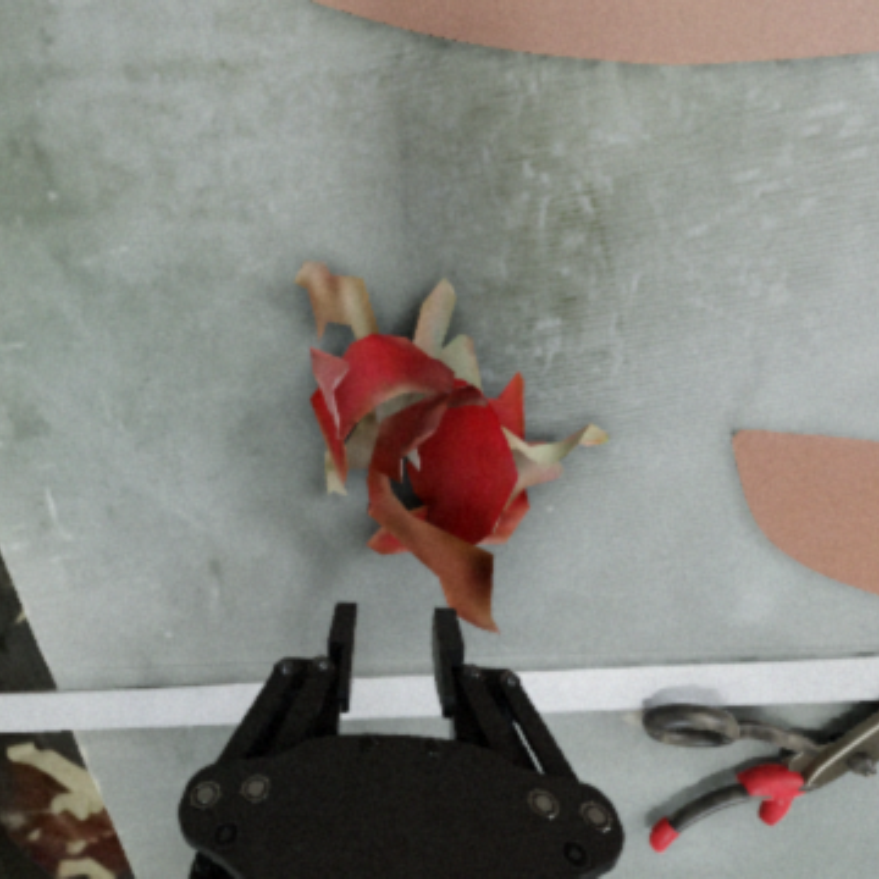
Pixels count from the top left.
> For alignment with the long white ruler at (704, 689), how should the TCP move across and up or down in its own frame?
Right: 6.2 inches, down: 3.4 inches
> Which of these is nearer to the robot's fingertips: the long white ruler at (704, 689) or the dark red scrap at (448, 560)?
The dark red scrap
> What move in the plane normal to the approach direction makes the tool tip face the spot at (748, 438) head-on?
Right: 5.8 inches, up: 1.8 inches
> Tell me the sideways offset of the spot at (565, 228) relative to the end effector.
Right: 2.5 inches
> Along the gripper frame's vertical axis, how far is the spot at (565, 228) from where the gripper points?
Up: 5.0 inches
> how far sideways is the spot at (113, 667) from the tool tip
Left: 5.8 inches
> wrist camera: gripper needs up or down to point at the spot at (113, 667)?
Down
